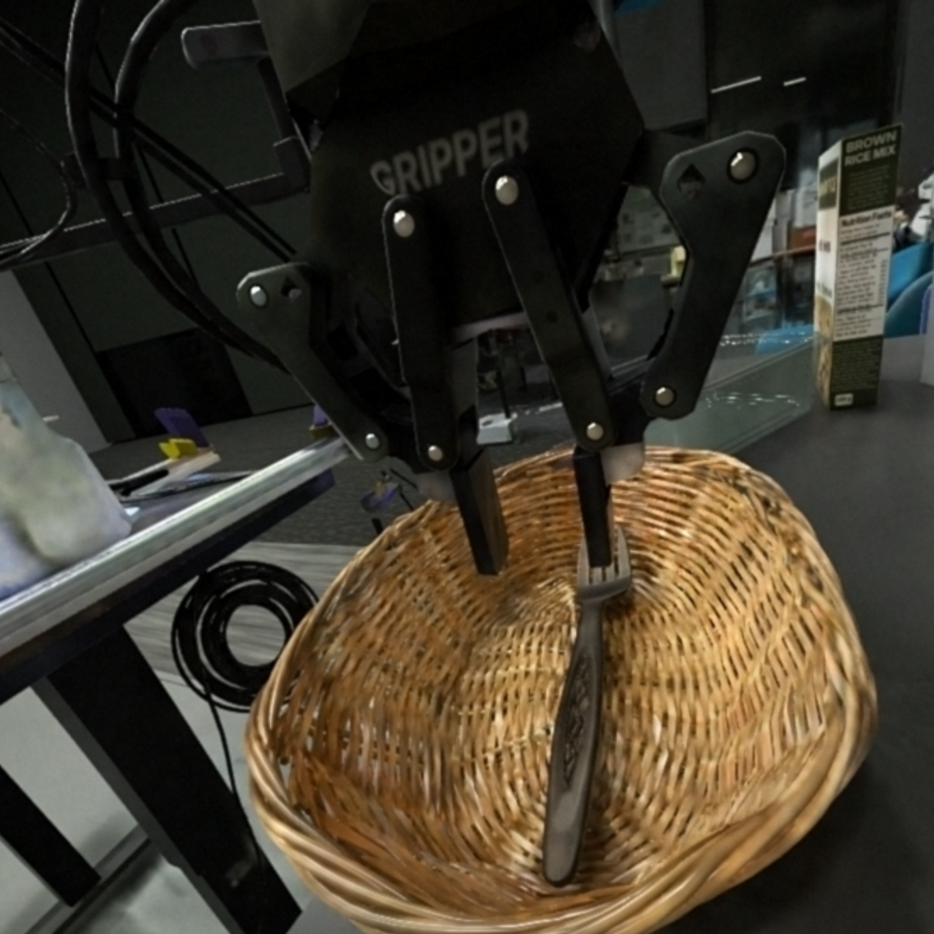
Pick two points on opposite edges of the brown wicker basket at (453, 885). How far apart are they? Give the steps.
Physical size: about 14.8 cm
Opposite edges: (283, 851), (831, 563)
Size in pixels = sqrt((831 - 283)^2 + (851 - 563)^2) = 619 px
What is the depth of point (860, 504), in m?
0.279
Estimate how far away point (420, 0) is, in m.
0.091
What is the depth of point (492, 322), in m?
0.136
